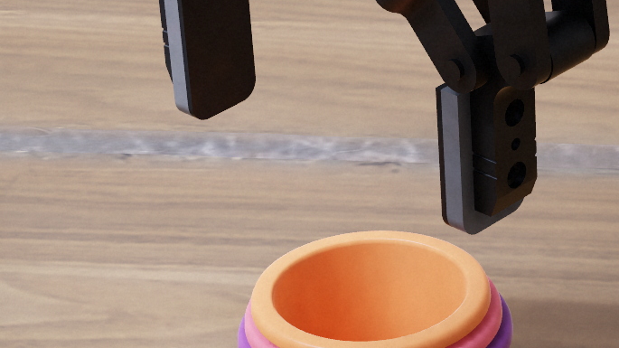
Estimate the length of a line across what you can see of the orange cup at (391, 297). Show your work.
Physical span ~ 5.9 cm
Endpoints: (251, 297), (490, 297)
Span in the image = 490 - 251 = 239 px
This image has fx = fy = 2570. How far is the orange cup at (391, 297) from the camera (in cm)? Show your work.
Depth = focal length * physical span / span in the image = 2570 * 5.9 / 239 = 63.4 cm
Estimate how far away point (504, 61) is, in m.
0.551
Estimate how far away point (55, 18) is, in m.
0.916
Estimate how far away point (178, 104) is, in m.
0.648
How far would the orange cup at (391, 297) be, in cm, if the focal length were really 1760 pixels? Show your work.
Depth = focal length * physical span / span in the image = 1760 * 5.9 / 239 = 43.4 cm
